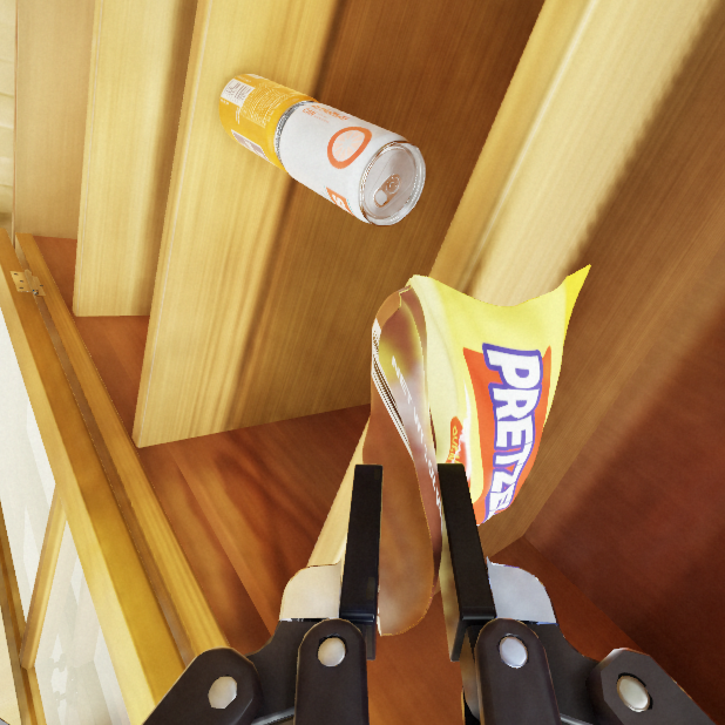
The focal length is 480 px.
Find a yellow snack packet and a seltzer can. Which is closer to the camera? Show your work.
Yellow snack packet: at (455, 373), depth ≈ 13.1 cm
Seltzer can: at (357, 161), depth ≈ 28.9 cm
Compare the depths: 13.1 < 28.9
Closer: yellow snack packet
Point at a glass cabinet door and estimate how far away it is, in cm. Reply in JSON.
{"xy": [40, 480], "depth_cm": 63.2}
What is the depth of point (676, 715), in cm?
7.5
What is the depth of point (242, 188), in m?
0.468
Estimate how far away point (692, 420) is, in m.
0.505
